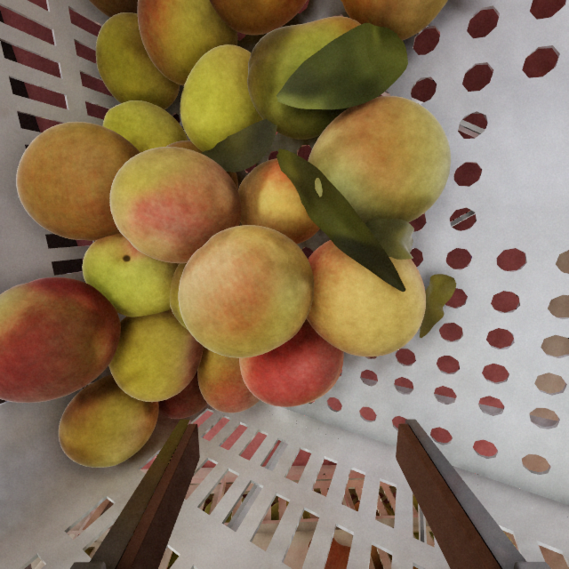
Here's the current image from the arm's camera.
sensor-to-pixel (559,263) distance: 9.5 inches
the yellow-green peach seen at (150,340) z-depth: 5.9 inches
deeper of pixel (9,150) and the reddish fruit seen at (76,339): Pixel (9,150)
pixel (260,205) observed depth: 4.9 inches
the reddish fruit seen at (76,339) / the yellow-green peach seen at (150,340) distance: 1.3 inches
farther object (pixel (357,61) | pixel (460,287)): Pixel (460,287)
range to pixel (116,197): 4.5 inches
